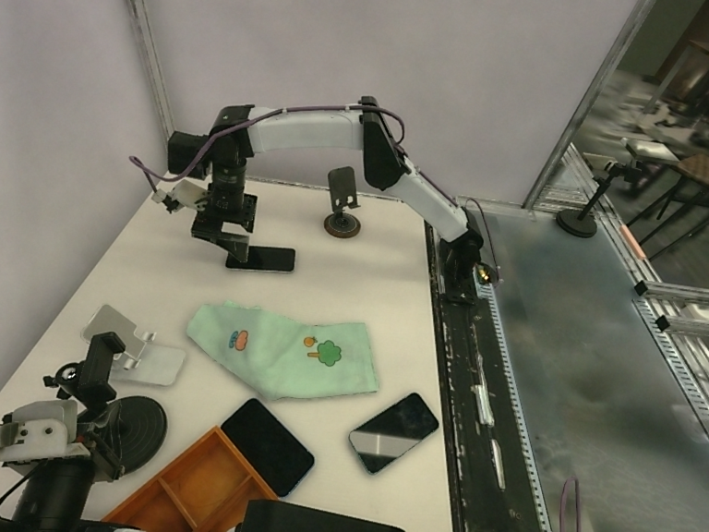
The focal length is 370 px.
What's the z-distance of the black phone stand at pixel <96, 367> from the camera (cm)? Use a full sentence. Relative to the camera, the black phone stand at pixel <96, 367> sits at a depth of 41.1cm.
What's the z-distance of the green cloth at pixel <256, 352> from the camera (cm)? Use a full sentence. Relative to the camera, the green cloth at pixel <256, 352> sits at a depth of 63.1cm.
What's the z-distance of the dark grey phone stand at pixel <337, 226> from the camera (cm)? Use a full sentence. Relative to the camera, the dark grey phone stand at pixel <337, 226> sits at a depth of 91.8cm.
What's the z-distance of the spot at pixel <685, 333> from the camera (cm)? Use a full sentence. Relative to the camera, the spot at pixel <685, 333> sits at a depth of 81.6cm.
